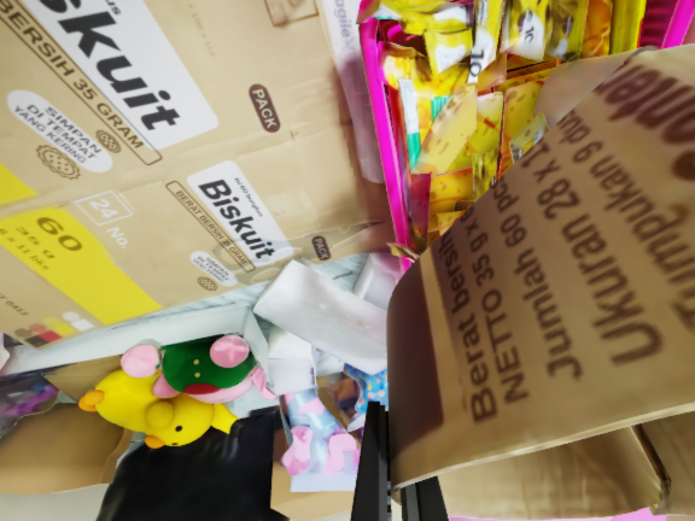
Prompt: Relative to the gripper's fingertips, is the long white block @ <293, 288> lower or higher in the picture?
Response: Higher

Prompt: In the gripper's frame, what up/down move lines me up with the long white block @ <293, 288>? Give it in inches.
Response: 1.3 inches down

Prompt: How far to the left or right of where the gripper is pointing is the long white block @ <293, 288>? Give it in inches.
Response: 3.8 inches left

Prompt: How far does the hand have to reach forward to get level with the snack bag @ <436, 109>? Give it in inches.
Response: 5.3 inches

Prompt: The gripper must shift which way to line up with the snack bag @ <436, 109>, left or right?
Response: Right

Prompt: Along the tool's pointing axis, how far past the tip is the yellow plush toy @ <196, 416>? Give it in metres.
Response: 0.207 metres

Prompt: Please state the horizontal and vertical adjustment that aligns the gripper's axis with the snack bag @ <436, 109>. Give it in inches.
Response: 1.3 inches right; 5.1 inches up

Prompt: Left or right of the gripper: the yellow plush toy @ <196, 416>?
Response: Left

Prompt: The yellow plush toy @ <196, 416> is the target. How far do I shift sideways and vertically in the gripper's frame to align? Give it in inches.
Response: 9.3 inches left; 8.1 inches down

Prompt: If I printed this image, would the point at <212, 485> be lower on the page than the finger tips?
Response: Yes

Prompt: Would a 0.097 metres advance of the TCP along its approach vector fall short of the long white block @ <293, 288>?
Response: Yes

